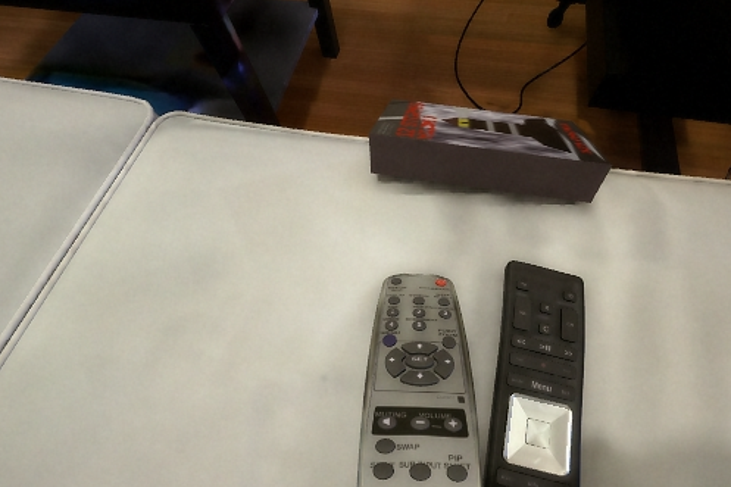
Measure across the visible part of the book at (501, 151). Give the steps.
Actual span ~ 17.0 cm
Opposite edges: (369, 133), (611, 166)
Span in pixels = sqrt((611 - 369)**2 + (166 - 133)**2) = 244 px
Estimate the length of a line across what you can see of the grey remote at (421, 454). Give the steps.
Actual span ~ 4.2 cm
Opposite edges: (358, 454), (480, 454)
Span in pixels = 480 - 358 = 122 px
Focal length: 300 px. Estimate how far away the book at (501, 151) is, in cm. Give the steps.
Depth = focal length * actual span / span in pixels = 300 * 17.0 / 244 = 20.9 cm
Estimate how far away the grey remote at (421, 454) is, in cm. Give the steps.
Depth = focal length * actual span / span in pixels = 300 * 4.2 / 122 = 10.3 cm
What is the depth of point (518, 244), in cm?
21.9
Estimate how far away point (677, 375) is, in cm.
18.6
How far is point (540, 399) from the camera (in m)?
0.157
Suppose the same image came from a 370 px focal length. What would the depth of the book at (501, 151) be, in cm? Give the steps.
Depth = focal length * actual span / span in pixels = 370 * 17.0 / 244 = 25.8 cm
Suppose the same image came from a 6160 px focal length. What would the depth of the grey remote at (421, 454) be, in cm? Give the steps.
Depth = focal length * actual span / span in pixels = 6160 * 4.2 / 122 = 212.1 cm
